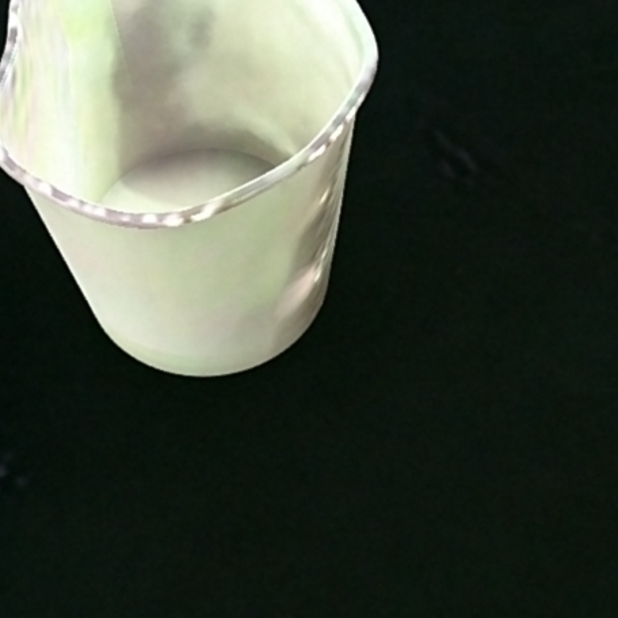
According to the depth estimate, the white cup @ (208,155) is 45 cm from the camera.
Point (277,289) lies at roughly 41 cm from the camera.
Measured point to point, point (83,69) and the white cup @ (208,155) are 4 cm apart.
